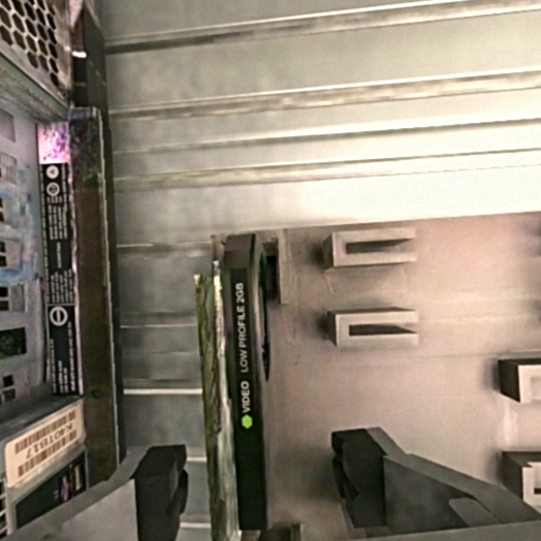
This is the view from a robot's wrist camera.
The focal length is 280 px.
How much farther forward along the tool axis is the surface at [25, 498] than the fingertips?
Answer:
2.9 cm
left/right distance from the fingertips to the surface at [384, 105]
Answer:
Right by 7.0 cm
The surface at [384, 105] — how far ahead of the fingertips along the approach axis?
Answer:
6.2 cm
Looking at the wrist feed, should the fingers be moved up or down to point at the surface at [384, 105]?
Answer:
Up
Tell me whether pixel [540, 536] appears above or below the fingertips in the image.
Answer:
Below
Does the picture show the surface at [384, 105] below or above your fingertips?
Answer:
Above
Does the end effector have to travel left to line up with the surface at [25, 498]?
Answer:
Yes
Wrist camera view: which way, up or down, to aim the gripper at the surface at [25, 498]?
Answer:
Down
